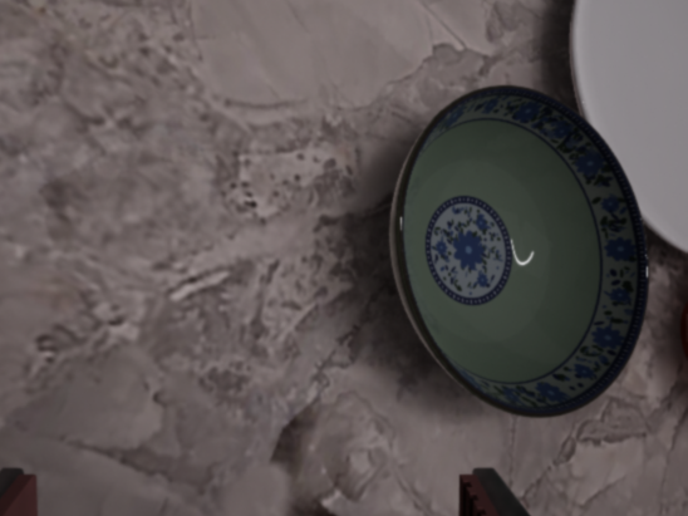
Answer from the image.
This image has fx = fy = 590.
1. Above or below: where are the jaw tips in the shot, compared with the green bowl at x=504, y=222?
Below
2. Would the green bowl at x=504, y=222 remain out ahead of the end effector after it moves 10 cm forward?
Yes
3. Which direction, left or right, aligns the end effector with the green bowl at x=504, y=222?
Right
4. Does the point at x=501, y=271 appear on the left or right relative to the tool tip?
Right
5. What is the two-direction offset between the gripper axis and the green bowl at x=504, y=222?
Right 12.9 cm / up 2.7 cm
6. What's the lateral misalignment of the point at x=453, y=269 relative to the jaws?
Right 9.6 cm
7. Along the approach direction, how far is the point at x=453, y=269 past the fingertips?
18.5 cm
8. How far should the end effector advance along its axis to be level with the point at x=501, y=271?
19.7 cm
